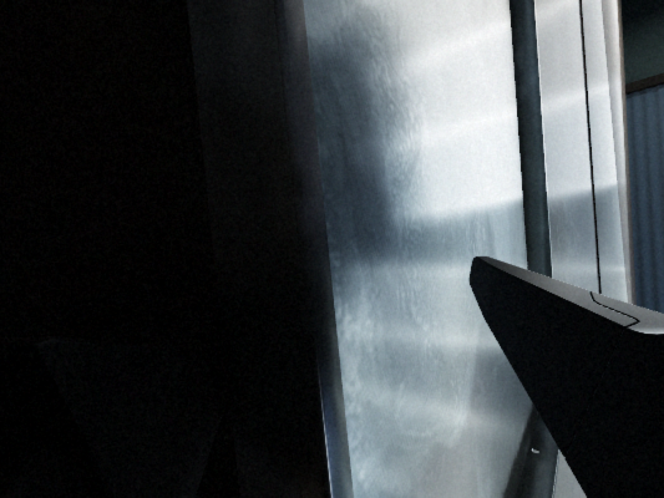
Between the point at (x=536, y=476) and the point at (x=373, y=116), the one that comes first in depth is the point at (x=373, y=116).
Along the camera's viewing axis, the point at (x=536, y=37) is 35.6 centimeters out.
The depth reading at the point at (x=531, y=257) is 38.5 centimeters.
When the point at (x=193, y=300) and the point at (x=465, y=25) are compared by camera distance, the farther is the point at (x=465, y=25).
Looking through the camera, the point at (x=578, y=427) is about 7.1 centimeters away.
